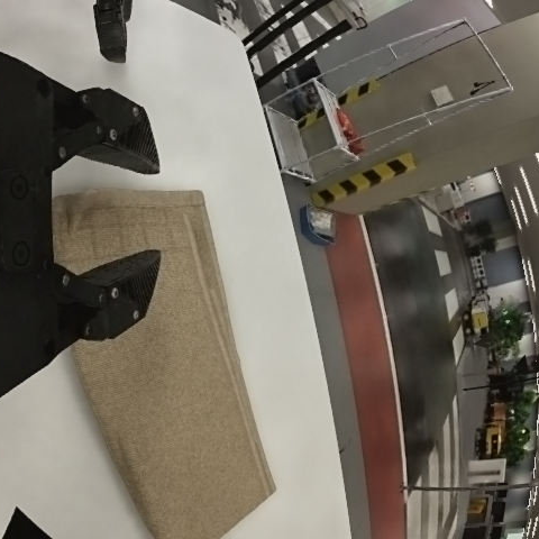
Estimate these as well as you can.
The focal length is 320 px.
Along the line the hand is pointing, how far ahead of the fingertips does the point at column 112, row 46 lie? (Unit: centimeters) About 6.2 cm
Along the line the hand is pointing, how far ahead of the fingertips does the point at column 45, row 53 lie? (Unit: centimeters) About 7.5 cm
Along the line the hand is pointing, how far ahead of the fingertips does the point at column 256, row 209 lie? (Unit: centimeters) About 27.6 cm
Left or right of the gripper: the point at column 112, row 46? Left
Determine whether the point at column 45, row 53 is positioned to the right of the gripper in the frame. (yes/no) No
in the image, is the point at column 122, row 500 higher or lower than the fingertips Lower
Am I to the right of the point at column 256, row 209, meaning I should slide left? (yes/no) No
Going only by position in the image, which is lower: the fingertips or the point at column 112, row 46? The fingertips
